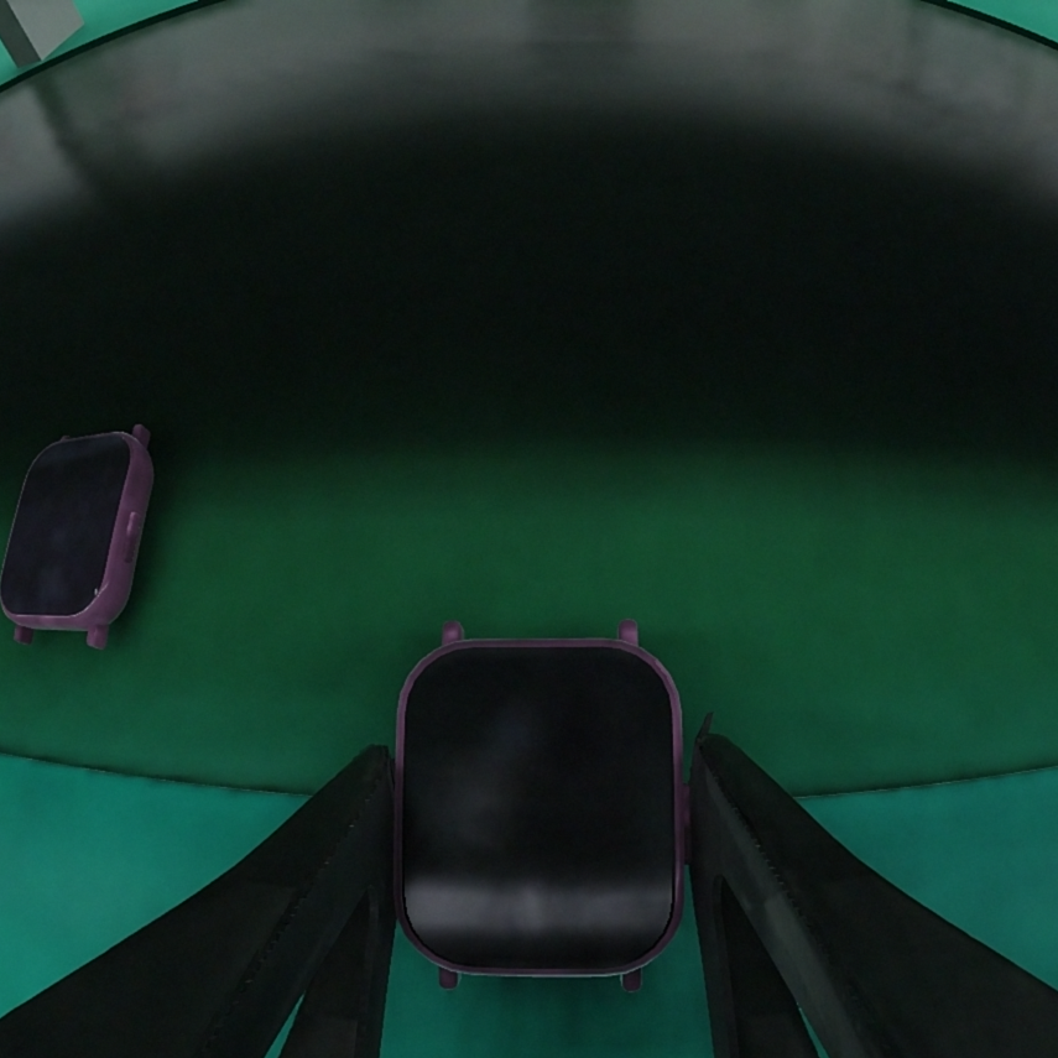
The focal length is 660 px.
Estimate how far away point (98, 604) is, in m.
0.111
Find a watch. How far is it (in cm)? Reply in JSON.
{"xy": [553, 842], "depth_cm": 7.8}
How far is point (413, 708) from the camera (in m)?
0.083
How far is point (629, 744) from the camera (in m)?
0.081
